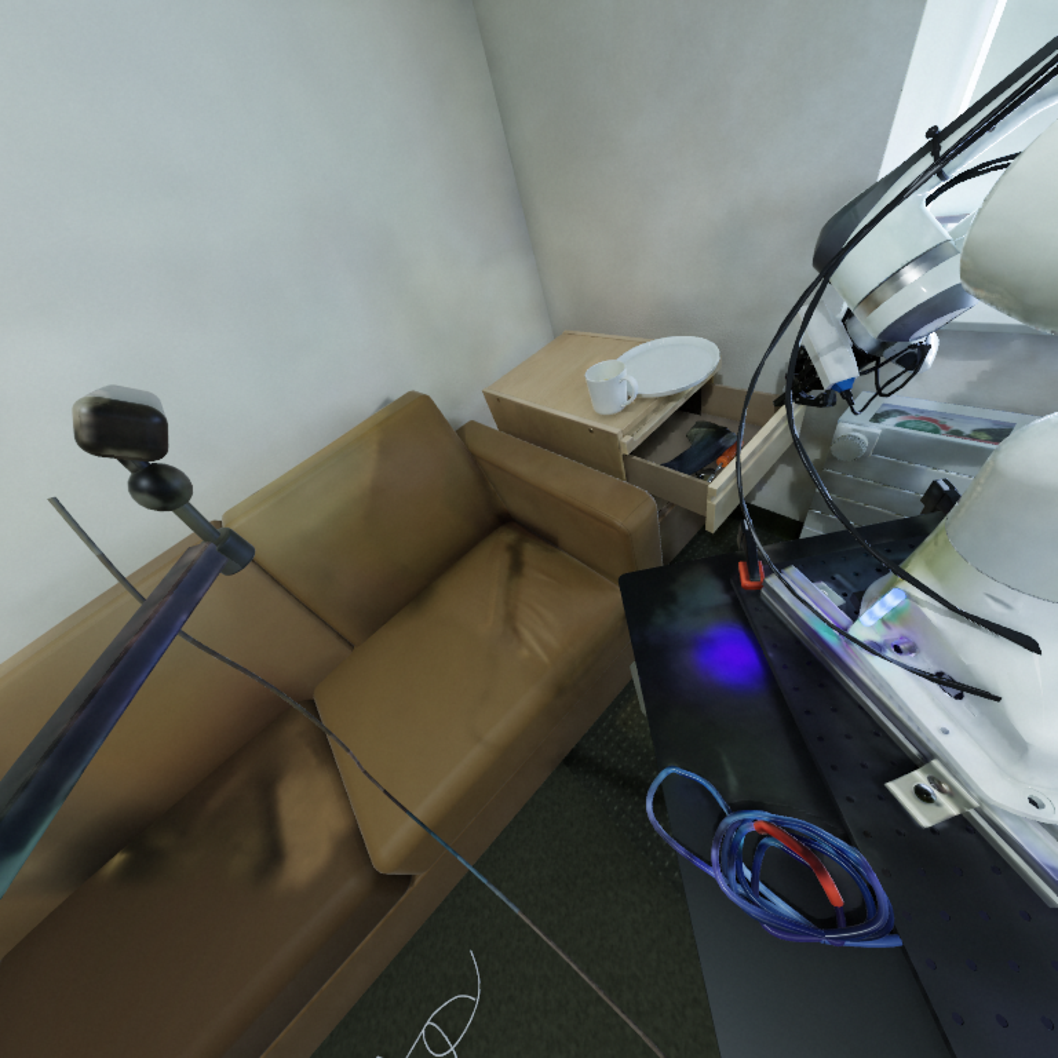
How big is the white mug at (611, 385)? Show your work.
Real size ≈ 12.3 cm
Opposite edges: (603, 361), (620, 410)
Apparent size = sqrt((620 - 603)^2 + (410 - 361)^2) = 52 px
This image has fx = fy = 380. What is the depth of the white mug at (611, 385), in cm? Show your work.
Depth = focal length * real size / apparent size = 380 * 12.3 / 52 = 89.9 cm
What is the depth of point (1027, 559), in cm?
24.5
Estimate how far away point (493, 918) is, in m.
0.942
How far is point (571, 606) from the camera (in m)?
0.903
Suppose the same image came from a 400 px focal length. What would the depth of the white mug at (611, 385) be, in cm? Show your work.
Depth = focal length * real size / apparent size = 400 * 12.3 / 52 = 94.6 cm
